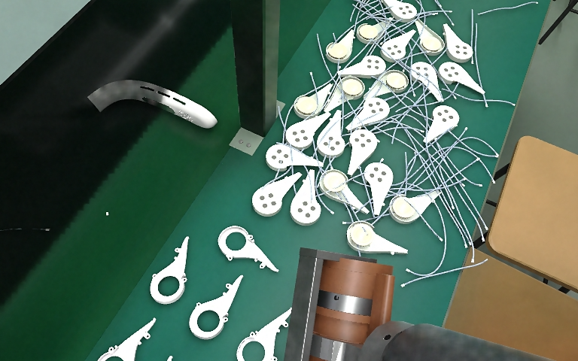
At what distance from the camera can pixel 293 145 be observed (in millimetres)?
733

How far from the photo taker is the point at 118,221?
2.263 feet

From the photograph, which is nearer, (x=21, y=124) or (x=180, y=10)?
(x=21, y=124)

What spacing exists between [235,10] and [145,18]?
422 millimetres

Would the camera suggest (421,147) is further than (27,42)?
Yes

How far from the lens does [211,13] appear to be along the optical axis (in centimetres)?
90.4

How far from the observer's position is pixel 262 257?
65.1 cm

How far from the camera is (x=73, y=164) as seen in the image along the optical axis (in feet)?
2.402

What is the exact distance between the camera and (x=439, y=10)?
90.1 cm

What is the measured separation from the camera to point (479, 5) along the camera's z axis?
0.923 metres

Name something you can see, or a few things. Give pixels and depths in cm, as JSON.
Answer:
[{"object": "curved shell", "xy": [114, 94], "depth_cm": 75.8}, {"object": "dark green post", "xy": [259, 111], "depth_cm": 69.1}]

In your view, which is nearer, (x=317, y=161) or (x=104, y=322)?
(x=104, y=322)

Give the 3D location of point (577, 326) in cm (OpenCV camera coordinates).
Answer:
(49.1, 24.8, 79.4)

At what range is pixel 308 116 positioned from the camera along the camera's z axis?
2.501ft

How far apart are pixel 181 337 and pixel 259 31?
394 mm

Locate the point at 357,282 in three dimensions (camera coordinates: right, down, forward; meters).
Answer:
(0.055, 0.082, 0.375)

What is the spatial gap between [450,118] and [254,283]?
16.61 inches

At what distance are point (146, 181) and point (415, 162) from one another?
0.424m
